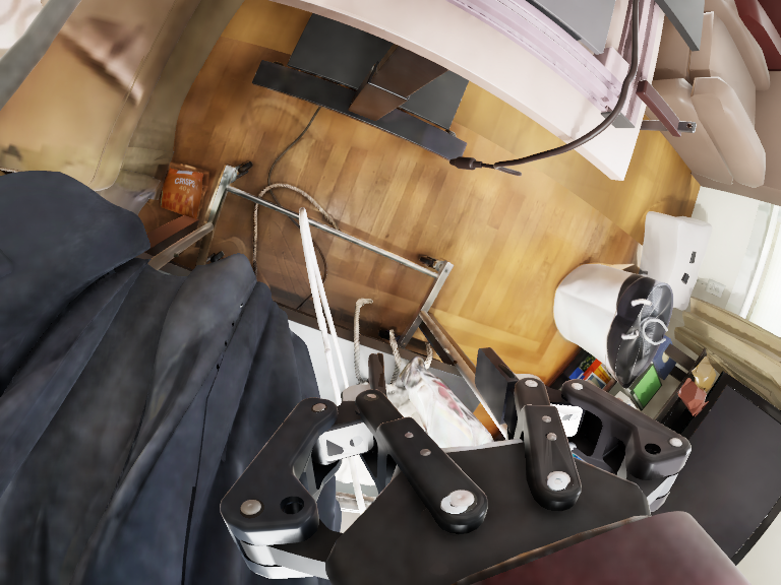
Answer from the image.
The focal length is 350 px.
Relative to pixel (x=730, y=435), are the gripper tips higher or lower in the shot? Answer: Higher.
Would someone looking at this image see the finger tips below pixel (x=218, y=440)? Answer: No.
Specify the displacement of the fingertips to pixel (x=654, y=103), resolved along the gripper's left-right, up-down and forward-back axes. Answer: Right: 32.6 centimetres, up: 23.6 centimetres and forward: 16.4 centimetres.
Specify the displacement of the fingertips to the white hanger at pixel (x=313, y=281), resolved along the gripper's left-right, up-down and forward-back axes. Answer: Left: 7.4 centimetres, up: 1.6 centimetres and forward: 13.5 centimetres.
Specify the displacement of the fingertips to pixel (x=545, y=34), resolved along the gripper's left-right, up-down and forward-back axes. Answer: Right: 16.6 centimetres, up: 28.6 centimetres and forward: 17.1 centimetres.
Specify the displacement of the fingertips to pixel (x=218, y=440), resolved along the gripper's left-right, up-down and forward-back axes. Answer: Left: 14.6 centimetres, down: 8.4 centimetres and forward: 4.5 centimetres.
